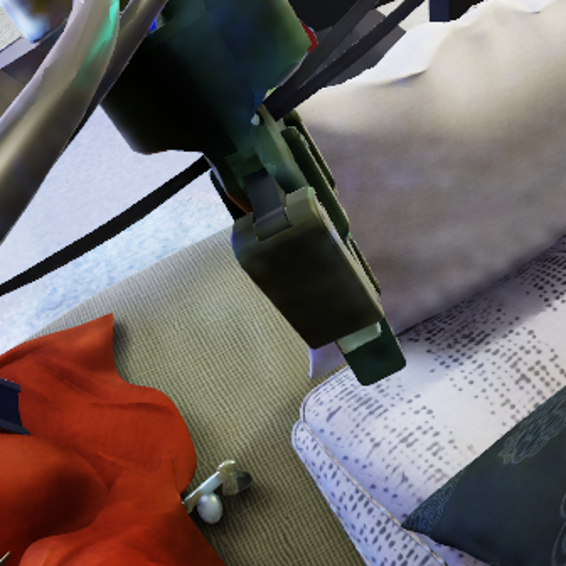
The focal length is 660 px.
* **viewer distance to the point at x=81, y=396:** 70 cm
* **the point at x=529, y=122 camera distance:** 44 cm
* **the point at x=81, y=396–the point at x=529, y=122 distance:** 54 cm
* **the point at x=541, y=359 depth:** 53 cm
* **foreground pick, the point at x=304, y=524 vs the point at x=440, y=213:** the point at x=440, y=213
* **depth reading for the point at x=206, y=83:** 19 cm
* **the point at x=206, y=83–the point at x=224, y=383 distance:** 58 cm
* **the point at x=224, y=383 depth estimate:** 74 cm
